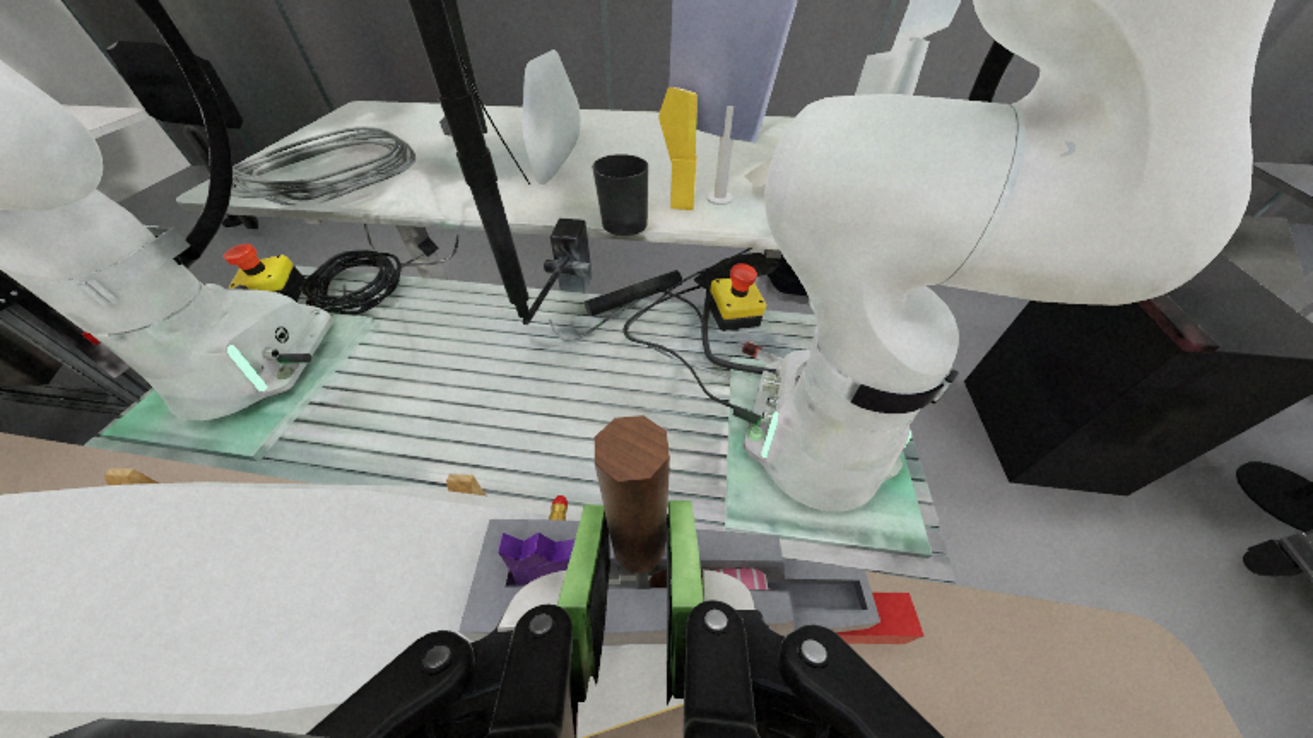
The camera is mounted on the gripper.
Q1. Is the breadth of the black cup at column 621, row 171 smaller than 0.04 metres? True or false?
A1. False.

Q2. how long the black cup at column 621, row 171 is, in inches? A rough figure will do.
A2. 5 inches.

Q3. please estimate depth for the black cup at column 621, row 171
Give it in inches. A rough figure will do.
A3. 29 inches.

